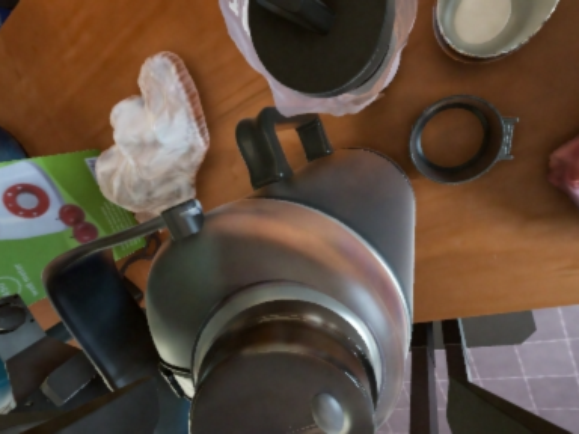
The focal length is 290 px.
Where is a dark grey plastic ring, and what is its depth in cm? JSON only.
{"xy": [486, 154], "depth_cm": 26.1}
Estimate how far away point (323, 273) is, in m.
0.101
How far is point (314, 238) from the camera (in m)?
0.106
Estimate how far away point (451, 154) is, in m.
0.280
